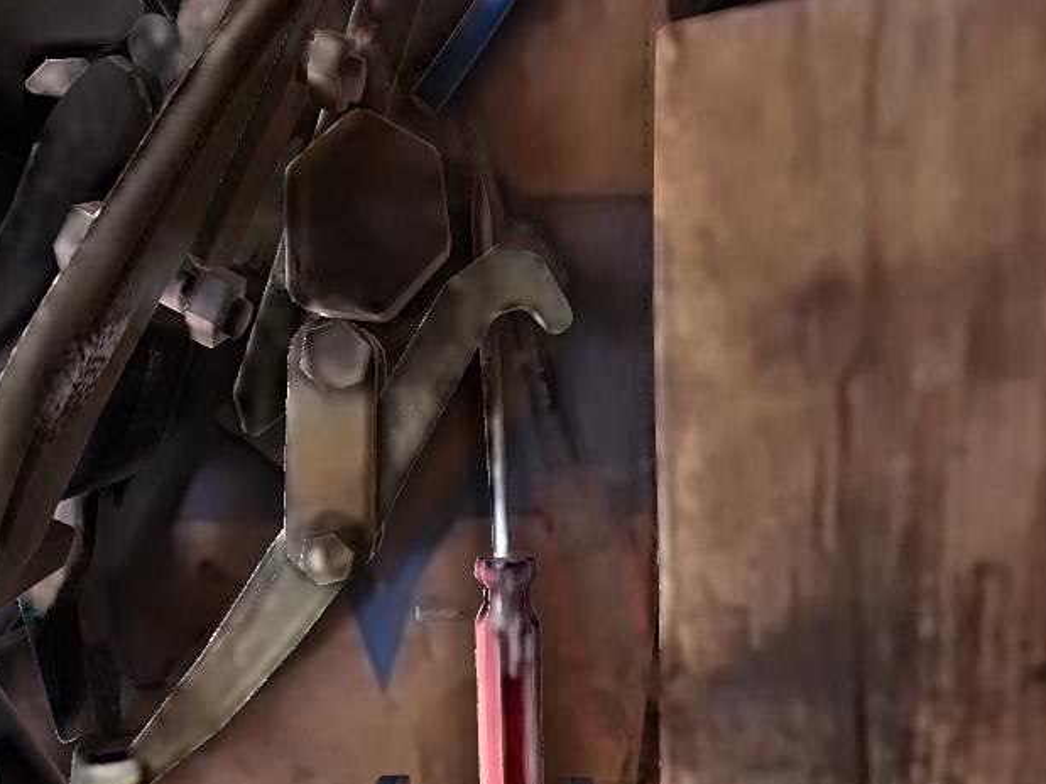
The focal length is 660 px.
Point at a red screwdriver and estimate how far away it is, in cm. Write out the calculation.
Location: (511, 745)
Edges: (476, 577), (537, 575)
Apparent size = √((537 − 476)² + (577 − 575)²) = 61 px
Real size ≈ 1.8 cm
Depth = focal length × real size / apparent size = 660 × 1.8 / 61 = 19.5 cm
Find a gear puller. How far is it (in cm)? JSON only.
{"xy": [205, 146], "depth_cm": 11.0}
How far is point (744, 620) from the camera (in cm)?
16.3
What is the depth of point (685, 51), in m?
0.152
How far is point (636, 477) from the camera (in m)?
0.202
